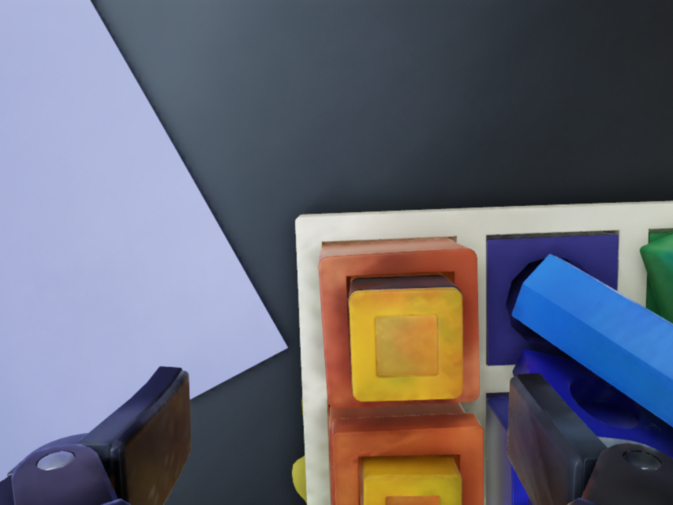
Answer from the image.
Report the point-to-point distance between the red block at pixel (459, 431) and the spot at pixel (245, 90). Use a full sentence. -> The vector from the red block at pixel (459, 431) to the spot at pixel (245, 90) has a length of 161mm.
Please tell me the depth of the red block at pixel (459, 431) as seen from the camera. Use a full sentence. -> Looking through the camera, the red block at pixel (459, 431) is about 197mm away.
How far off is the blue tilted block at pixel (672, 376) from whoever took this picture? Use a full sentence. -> Along the camera's viewing axis, the blue tilted block at pixel (672, 376) is 177mm out.
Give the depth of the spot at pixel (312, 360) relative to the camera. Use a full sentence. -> The spot at pixel (312, 360) has a depth from the camera of 230mm.
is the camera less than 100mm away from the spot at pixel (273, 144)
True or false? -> false
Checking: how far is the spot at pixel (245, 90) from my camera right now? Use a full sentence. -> The camera is separated from the spot at pixel (245, 90) by 233mm.
